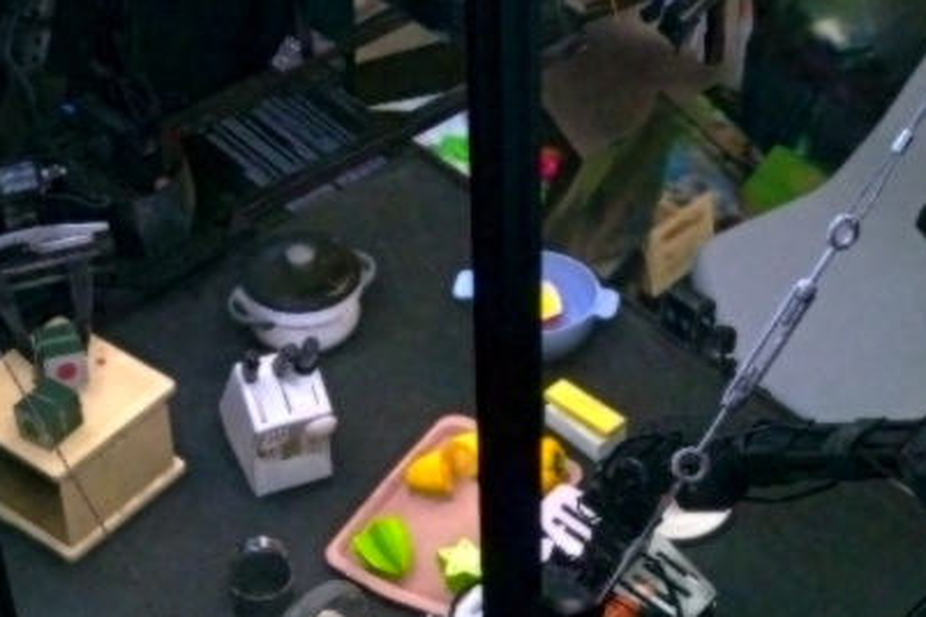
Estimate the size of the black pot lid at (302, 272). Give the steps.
Actual size ≈ 11.9 cm
Opposite edges: (238, 272), (362, 272)
Apparent size = 362 - 238 = 124 px
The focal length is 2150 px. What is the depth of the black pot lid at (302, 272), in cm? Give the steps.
Depth = focal length × actual size / apparent size = 2150 × 11.9 / 124 = 206.3 cm
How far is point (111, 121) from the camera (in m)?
2.069
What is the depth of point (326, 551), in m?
1.865
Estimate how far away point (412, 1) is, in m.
2.441
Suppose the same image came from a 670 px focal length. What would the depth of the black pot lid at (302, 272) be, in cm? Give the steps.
Depth = focal length × actual size / apparent size = 670 × 11.9 / 124 = 64.3 cm
